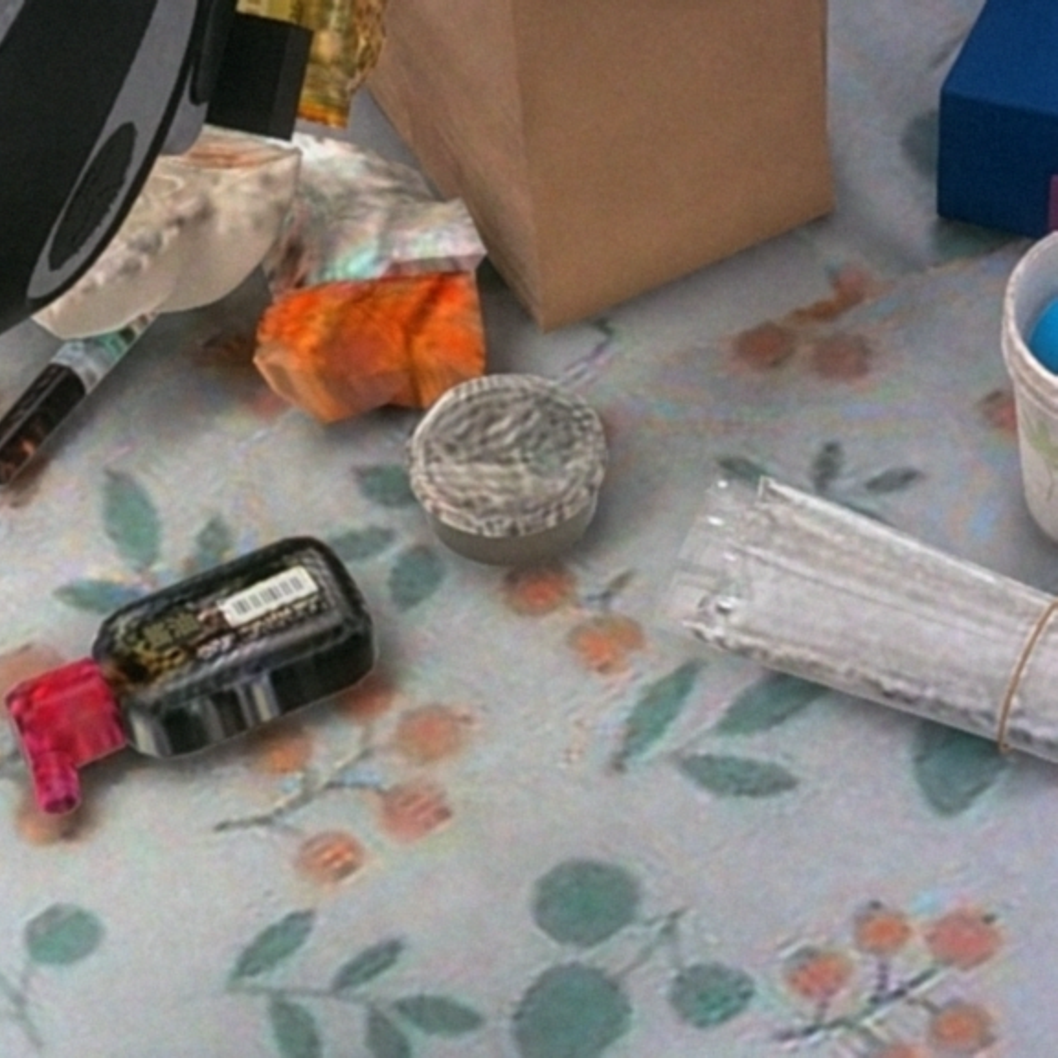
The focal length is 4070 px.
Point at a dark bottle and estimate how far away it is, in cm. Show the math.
Pixel: (289, 630)
Edge pixels: (114, 698), (361, 594)
Size in the image = sqrt((361 - 114)**2 + (698 - 594)**2) = 268 px
True size ~ 7.8 cm
Depth = focal length * true size / size in the image = 4070 * 7.8 / 268 = 118.5 cm
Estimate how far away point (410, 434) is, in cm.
122.0
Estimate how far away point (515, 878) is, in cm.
114.5
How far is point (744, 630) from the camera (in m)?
1.162
